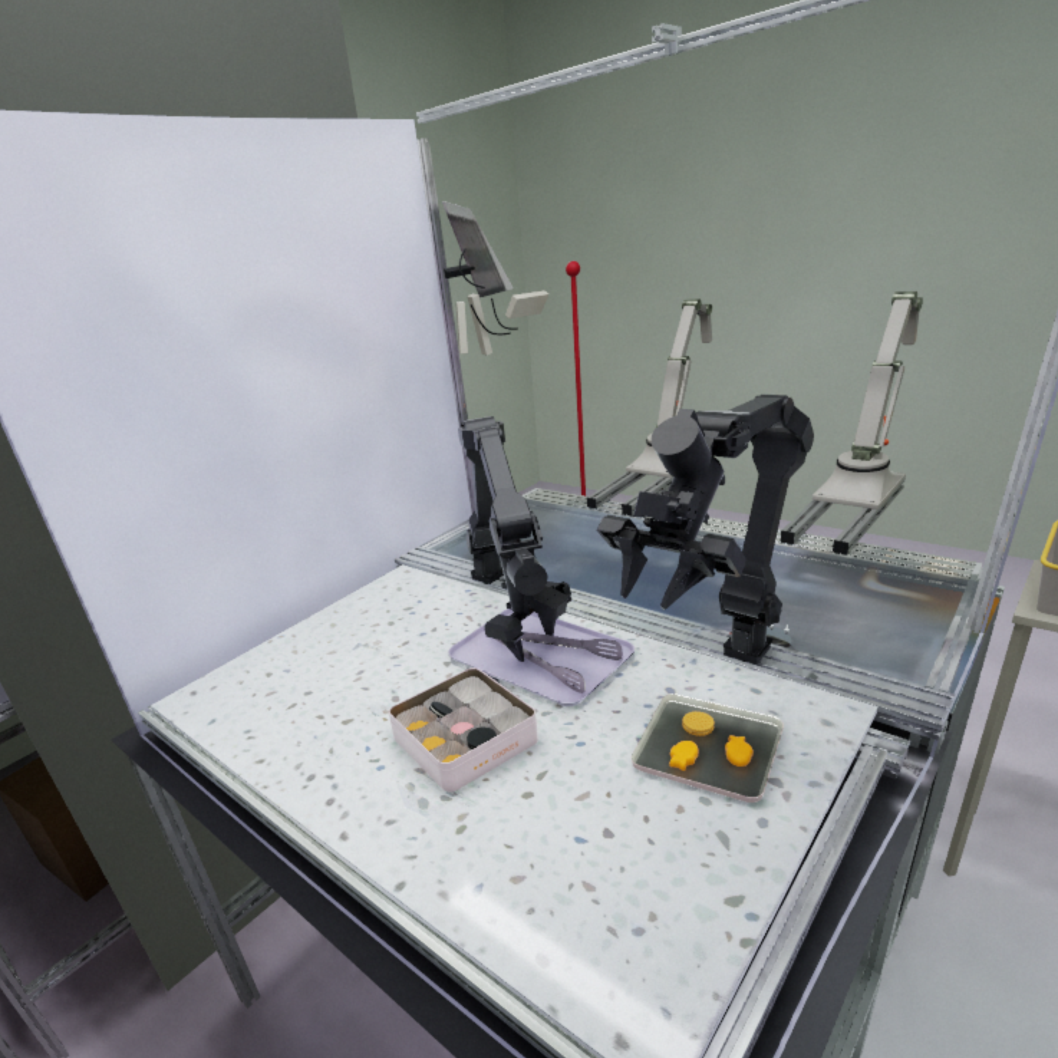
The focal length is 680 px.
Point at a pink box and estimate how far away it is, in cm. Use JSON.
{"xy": [448, 773], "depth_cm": 98.1}
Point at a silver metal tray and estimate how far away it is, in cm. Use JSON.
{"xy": [711, 760], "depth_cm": 98.8}
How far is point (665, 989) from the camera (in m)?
0.71
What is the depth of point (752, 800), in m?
0.91
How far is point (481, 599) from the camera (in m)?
1.51
